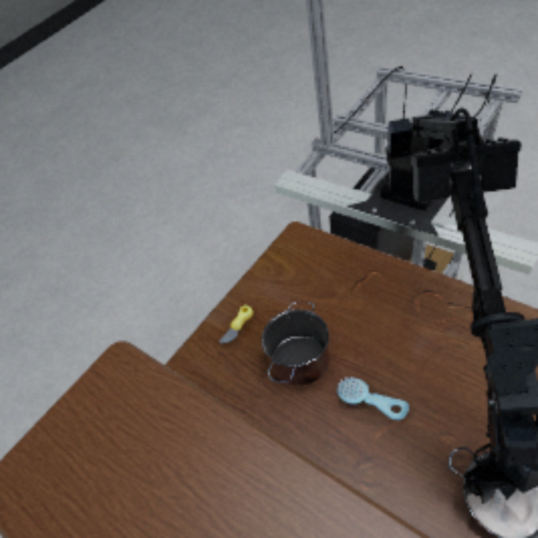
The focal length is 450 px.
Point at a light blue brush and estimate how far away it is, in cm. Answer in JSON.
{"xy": [347, 393], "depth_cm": 64.0}
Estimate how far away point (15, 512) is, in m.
0.514
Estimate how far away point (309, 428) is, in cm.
63.6
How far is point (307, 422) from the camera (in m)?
0.641
